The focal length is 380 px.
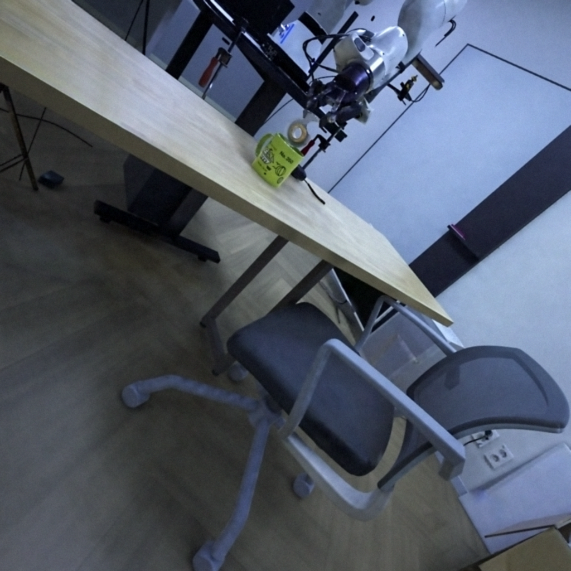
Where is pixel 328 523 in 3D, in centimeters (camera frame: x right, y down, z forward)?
(13.9, 77.7, 123.8)

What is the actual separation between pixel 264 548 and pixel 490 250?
6.673 ft

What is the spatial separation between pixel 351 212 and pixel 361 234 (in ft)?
0.750

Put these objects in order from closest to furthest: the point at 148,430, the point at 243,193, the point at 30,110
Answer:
the point at 243,193 < the point at 148,430 < the point at 30,110

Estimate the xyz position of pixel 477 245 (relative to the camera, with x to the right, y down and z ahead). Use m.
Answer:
(1.193, -0.248, 2.359)

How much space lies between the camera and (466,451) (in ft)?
6.766

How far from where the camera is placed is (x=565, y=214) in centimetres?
209.0

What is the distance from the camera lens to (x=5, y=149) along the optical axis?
4.611 ft

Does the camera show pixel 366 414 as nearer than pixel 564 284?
Yes

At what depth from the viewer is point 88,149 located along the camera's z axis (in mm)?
1819

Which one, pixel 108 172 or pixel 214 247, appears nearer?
pixel 108 172

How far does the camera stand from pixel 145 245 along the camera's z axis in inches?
63.00

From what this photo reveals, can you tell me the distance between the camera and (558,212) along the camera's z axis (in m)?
2.116

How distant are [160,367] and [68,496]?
45.0 cm

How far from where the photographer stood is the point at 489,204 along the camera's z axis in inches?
93.92

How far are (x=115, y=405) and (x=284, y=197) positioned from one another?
0.701 m

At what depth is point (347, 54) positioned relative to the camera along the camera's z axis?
0.895 meters
